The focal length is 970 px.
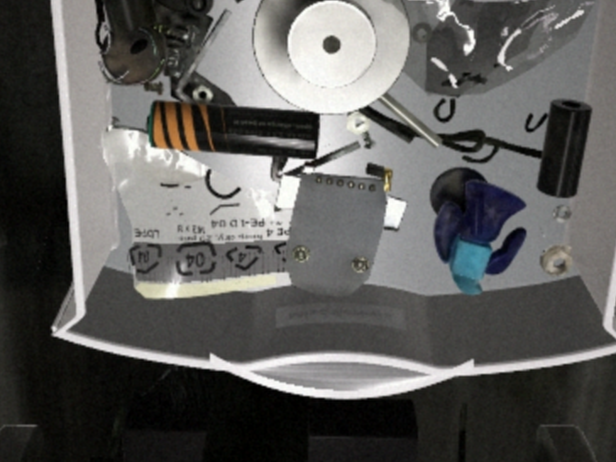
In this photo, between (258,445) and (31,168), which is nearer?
(258,445)

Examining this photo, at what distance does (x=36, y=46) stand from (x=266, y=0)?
1.06m

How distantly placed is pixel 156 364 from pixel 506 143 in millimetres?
1214

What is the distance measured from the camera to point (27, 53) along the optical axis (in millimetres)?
1254

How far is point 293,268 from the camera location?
294mm

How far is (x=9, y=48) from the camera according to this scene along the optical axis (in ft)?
4.11

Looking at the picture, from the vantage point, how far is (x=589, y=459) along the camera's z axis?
0.15 meters

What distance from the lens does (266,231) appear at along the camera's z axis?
0.30 metres

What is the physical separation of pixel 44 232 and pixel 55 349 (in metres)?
0.19

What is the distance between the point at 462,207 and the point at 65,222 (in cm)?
101.7

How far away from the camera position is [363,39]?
0.861 feet

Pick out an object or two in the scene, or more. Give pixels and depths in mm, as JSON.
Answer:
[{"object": "battery", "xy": [219, 134], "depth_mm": 279}, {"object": "plastic bag", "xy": [254, 247], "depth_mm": 298}, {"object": "metal pulley", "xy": [351, 68], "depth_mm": 266}, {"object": "black spacer", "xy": [569, 132], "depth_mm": 279}, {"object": "black looped cord", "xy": [474, 136], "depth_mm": 289}, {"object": "gray flat component", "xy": [334, 231], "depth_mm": 288}]

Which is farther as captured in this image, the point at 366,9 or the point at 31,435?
the point at 366,9

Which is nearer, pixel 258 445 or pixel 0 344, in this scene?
pixel 258 445

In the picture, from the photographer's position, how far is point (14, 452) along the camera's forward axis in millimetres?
155

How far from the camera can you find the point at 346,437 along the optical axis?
126.4 cm

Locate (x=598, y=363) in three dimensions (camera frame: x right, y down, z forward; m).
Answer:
(0.432, 0.196, 1.442)

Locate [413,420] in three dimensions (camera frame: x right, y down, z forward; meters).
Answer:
(0.142, 0.254, 1.297)
